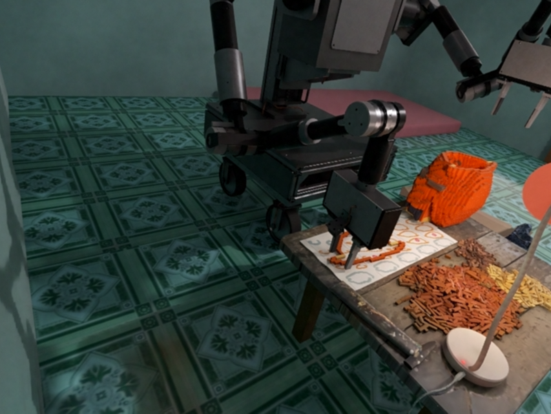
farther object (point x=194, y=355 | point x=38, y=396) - point x=194, y=355
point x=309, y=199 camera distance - 103.8cm
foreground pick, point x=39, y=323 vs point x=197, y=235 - point x=39, y=323
